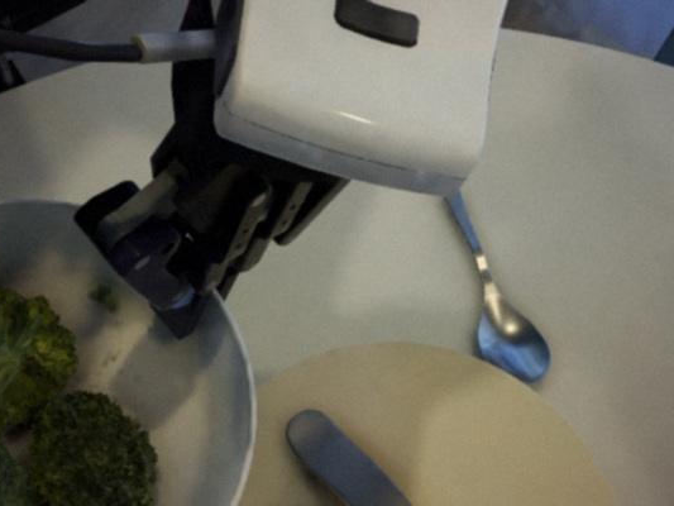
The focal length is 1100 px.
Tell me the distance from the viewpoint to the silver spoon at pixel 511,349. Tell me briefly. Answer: It's roughly 65.5 centimetres from the lens.
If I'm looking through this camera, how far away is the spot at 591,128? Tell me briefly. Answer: Somewhere near 73.3 centimetres.
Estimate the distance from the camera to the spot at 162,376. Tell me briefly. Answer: I'd say 46.0 centimetres.
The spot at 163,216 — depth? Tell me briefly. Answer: Looks like 35.9 centimetres.
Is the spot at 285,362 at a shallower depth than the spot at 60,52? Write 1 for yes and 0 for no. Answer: 0
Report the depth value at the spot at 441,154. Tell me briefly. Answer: Estimated at 26.1 centimetres.
